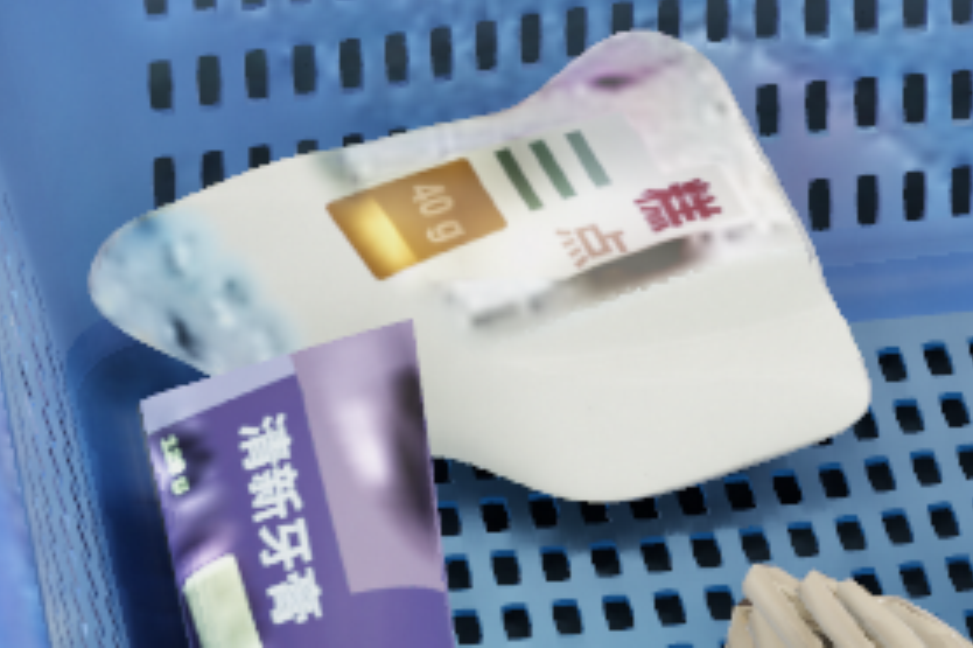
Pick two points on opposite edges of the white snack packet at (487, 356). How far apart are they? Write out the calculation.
Physical span ≈ 5.8 cm
Endpoints: (404, 133), (537, 490)
Span in the image = √((537 - 404)² + (490 - 133)²) = 381 px
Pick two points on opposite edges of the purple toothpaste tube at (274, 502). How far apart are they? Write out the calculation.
Physical span ≈ 4.0 cm
Endpoints: (164, 517), (433, 482)
Span in the image = √((433 - 164)² + (517 - 482)²) = 271 px
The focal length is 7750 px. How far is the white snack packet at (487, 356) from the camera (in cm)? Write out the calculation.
Distance = focal length × physical span / span in the image = 7750 × 5.8 / 381 = 118.0 cm
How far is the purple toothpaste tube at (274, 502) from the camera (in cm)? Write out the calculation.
Distance = focal length × physical span / span in the image = 7750 × 4.0 / 271 = 114.4 cm
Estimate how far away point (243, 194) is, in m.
1.175
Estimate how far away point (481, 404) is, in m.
1.170
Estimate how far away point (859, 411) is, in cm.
117.0
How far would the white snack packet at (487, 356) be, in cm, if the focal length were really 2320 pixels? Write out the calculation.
Distance = focal length × physical span / span in the image = 2320 × 5.8 / 381 = 35.3 cm
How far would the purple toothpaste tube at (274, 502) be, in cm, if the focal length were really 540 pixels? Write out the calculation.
Distance = focal length × physical span / span in the image = 540 × 4.0 / 271 = 8.0 cm
